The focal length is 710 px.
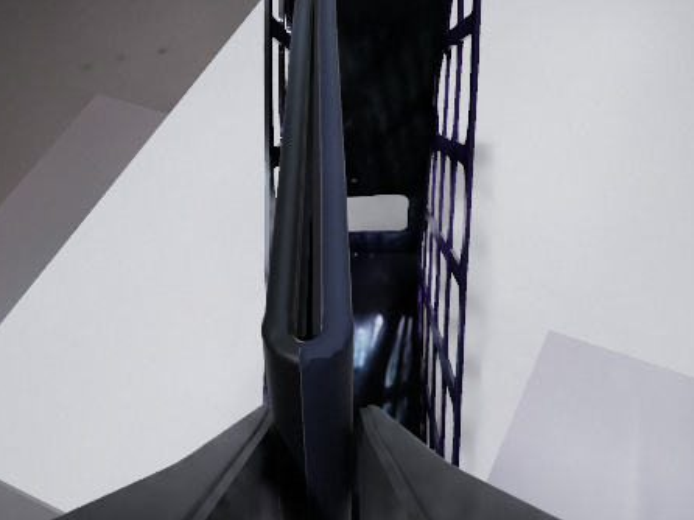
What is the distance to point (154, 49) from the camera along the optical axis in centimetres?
179.9

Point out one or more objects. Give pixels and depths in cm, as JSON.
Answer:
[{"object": "black notebook", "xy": [302, 234], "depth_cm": 10.5}]

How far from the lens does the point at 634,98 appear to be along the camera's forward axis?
566 mm

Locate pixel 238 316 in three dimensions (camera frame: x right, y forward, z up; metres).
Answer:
(-0.070, 0.460, -0.037)

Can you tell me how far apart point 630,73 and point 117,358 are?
17.81 inches

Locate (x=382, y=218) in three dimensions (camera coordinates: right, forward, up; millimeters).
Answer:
(25, 504, 29)

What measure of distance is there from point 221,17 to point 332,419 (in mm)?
1920

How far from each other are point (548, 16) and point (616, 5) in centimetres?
6.3

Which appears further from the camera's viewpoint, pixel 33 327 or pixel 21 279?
pixel 21 279

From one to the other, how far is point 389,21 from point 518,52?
0.304 metres

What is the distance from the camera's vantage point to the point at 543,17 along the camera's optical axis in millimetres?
627

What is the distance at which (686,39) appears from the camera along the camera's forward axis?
1.984 ft

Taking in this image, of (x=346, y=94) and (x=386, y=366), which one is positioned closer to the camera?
(x=346, y=94)

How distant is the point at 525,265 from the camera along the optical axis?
1.568 feet

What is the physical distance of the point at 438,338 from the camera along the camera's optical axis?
32.2 centimetres

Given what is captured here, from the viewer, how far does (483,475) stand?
1.303ft

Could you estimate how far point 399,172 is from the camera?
417mm

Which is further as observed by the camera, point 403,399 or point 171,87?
point 171,87
